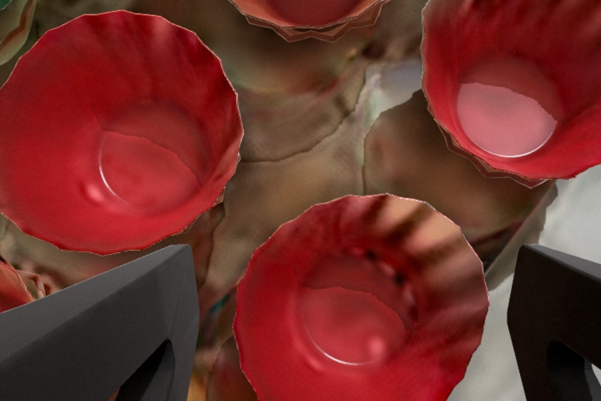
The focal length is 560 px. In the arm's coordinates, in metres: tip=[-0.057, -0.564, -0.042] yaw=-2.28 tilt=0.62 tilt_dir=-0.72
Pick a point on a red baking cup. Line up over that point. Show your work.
Red baking cup: pixel (416, 296)
Spot straight below the gripper: (344, 282)
Gap right in the image ≈ 0.015 m
Gap up in the image ≈ -0.003 m
Image right, in the arm's axes = (cos(yaw), sin(yaw)) = (cos(-2.28), sin(-2.28)) = (-0.651, -0.759)
Image up, in the arm's axes = (-sin(yaw), cos(yaw)) = (0.759, -0.651)
Move = gap right * image right + gap up * image up = 0.015 * (-0.651, -0.759) + (-0.003) * (0.759, -0.651) = (-0.012, -0.009) m
New position = tip + move = (-0.057, -0.564) + (-0.012, -0.009) = (-0.069, -0.573) m
Length of the move = sqrt((-0.012)^2 + (-0.009)^2) = 0.015 m
Lined up before the move (within 0.02 m)? 0.015 < 0.02, so yes
